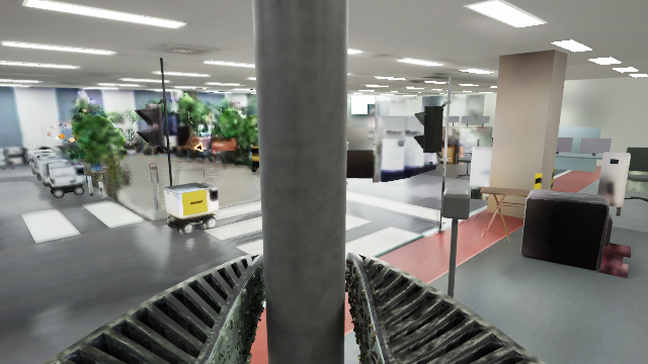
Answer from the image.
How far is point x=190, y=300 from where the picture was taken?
~7.7 centimetres.
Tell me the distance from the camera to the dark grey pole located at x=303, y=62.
~6.4 centimetres.
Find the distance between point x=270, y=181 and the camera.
~7.1 centimetres.
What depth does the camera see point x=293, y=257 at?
~7.2 centimetres.
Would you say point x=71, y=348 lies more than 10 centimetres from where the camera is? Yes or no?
No.
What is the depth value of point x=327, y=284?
~7.5 centimetres.
